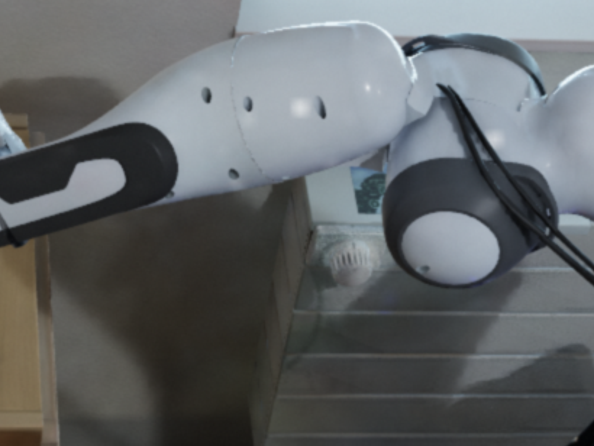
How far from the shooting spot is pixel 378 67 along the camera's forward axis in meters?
1.594

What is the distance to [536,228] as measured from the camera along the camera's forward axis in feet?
5.140

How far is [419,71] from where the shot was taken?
5.397 ft

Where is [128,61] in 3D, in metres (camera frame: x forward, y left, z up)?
(2.362, 0.176, 0.168)

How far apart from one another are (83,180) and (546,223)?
328 millimetres

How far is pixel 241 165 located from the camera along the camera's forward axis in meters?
1.627

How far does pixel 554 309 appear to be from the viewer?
2563mm

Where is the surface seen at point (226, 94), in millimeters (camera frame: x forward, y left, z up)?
(1613, 50, 91)

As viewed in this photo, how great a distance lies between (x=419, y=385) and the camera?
2.637 meters

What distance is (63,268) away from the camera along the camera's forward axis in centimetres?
258.7

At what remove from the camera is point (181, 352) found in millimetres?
2723

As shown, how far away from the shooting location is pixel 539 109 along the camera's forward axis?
5.320 ft

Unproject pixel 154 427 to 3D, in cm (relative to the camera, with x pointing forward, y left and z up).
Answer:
(282.5, 17.8, -25.6)
